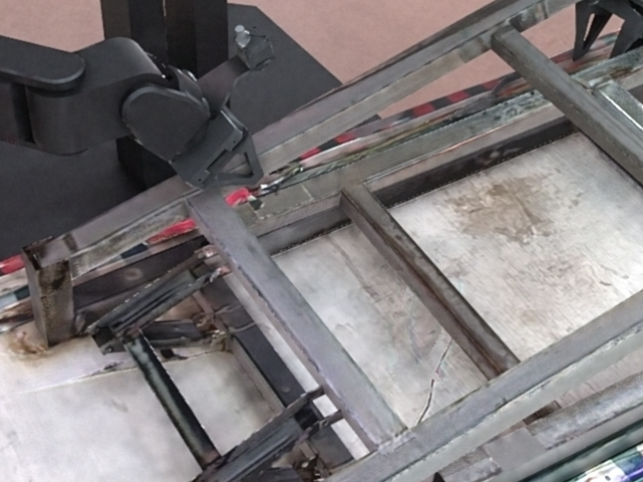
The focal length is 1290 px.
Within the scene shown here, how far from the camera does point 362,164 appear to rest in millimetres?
1320

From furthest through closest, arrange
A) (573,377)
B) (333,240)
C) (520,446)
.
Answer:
(333,240) > (520,446) > (573,377)

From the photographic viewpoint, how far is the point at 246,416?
116.0cm

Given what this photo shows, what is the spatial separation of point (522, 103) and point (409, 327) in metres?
0.304

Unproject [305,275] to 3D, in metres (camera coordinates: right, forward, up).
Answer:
(-0.016, 1.285, -0.034)

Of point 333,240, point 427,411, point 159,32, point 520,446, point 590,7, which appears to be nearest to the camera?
point 520,446

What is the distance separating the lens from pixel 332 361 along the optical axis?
3.398 feet

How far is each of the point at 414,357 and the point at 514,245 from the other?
0.613 feet

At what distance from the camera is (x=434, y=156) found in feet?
4.400

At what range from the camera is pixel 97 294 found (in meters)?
1.209

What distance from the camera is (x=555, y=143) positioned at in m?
1.440

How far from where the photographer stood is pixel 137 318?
3.721 ft

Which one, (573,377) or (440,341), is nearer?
(573,377)

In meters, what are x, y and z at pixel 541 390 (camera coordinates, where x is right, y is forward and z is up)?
(0.169, 1.000, -0.116)

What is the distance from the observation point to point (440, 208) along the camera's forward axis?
1.360 meters

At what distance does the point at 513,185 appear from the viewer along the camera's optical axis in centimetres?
139.0

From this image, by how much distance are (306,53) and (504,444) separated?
1080 millimetres

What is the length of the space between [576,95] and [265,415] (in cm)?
40.6

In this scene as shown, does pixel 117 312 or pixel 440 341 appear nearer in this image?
pixel 117 312

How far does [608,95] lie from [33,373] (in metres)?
0.676

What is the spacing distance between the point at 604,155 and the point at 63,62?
0.657 m

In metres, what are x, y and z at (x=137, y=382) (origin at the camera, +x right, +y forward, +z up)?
(-0.171, 1.180, -0.132)

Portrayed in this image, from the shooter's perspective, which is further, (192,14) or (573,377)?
(192,14)
